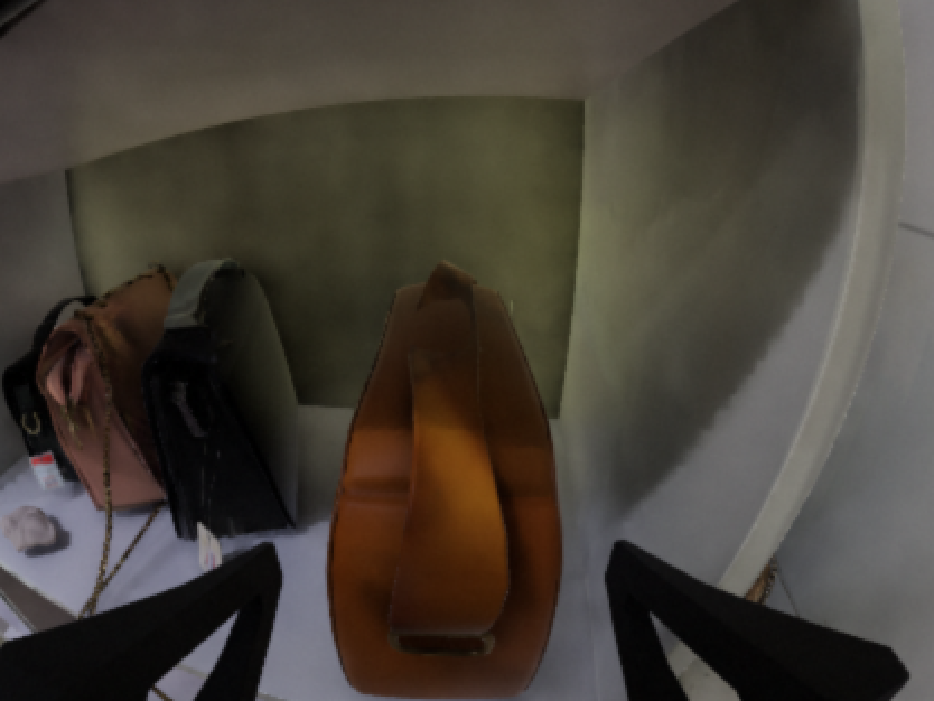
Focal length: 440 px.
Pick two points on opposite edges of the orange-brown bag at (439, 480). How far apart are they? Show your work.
Physical span ≈ 7.2 cm
Opposite edges: (340, 471), (559, 491)
Span in the image = sqrt((559 - 340)^2 + (491 - 471)^2) = 220 px
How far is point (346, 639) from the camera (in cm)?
14.7
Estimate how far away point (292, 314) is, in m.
0.436
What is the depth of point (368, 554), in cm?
12.9
